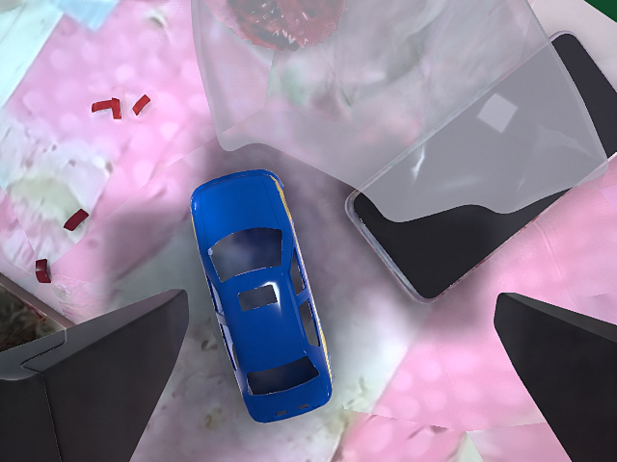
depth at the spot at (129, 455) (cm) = 7.9
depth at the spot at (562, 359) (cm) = 8.1
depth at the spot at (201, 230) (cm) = 19.4
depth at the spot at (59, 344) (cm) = 6.7
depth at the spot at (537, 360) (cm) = 8.9
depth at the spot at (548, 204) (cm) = 21.3
